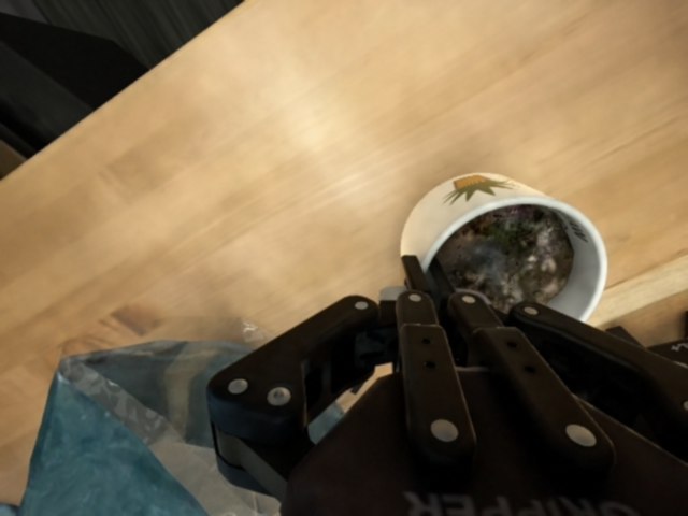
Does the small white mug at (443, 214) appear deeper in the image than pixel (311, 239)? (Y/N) N
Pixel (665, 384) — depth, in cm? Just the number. 8.8
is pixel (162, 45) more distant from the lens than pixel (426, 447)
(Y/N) Y
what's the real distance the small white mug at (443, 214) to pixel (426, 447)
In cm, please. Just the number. 10.9
